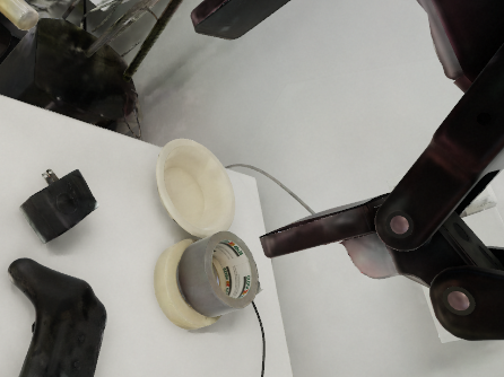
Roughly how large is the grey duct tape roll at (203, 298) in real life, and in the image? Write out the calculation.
Real span ≈ 11.1 cm
Edges: (181, 290), (254, 259)
Span in the image = √((254 − 181)² + (290 − 259)²) = 79 px
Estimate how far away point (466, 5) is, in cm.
9.2
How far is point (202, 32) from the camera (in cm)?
14.8
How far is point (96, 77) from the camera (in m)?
1.07
